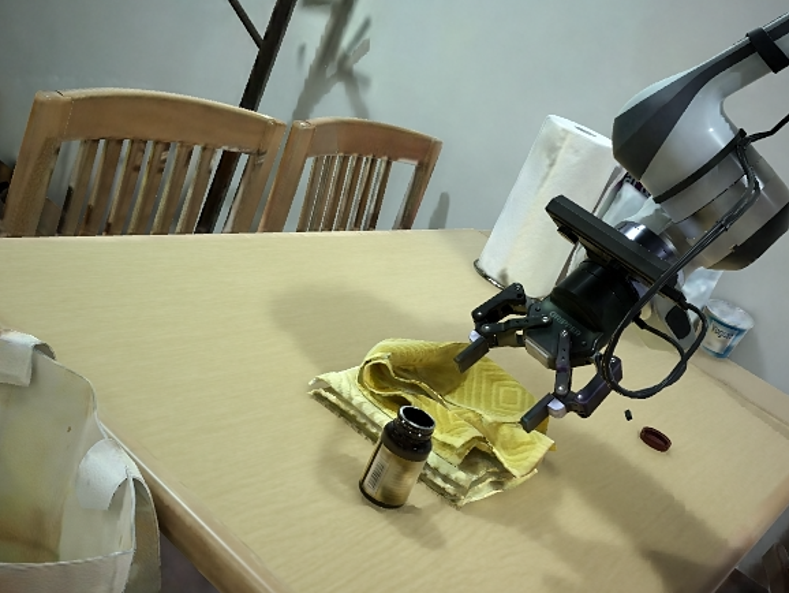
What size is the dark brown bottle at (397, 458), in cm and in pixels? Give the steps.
Real span: about 9.3 cm
Opposite edges: (375, 505), (421, 410)
Span in the image = sqrt((421 - 375)^2 + (505 - 410)^2) = 106 px
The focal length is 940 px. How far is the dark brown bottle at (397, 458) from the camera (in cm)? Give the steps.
Depth = focal length * real span / span in the image = 940 * 9.3 / 106 = 82.5 cm
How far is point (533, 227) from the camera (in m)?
1.530
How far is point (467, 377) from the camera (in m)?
1.048
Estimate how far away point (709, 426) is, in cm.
138.0
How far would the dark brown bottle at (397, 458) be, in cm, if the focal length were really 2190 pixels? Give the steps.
Depth = focal length * real span / span in the image = 2190 * 9.3 / 106 = 192.1 cm
